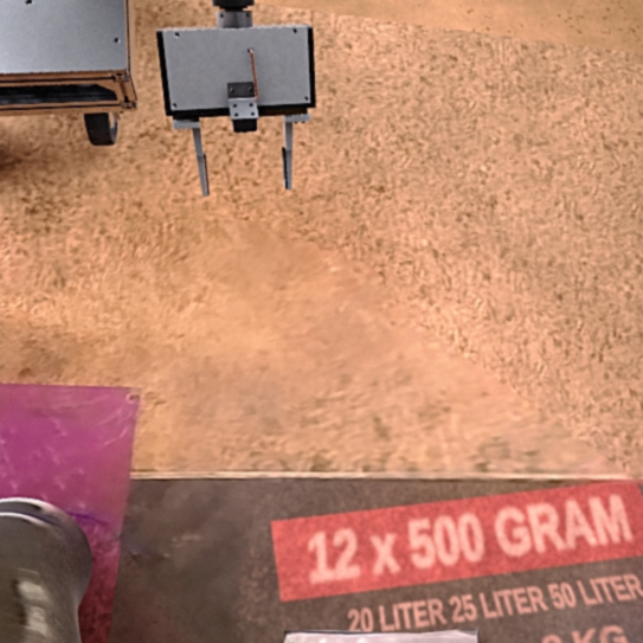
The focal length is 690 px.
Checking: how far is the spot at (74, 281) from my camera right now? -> 1.45 meters.
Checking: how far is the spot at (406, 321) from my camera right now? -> 1.50 meters.
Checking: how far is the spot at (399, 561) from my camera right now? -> 1.40 meters.
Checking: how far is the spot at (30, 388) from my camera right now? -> 1.40 meters.
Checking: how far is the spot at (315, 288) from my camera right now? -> 1.50 meters.
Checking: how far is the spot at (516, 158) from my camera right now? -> 1.63 meters.
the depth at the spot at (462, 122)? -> 1.63 meters.
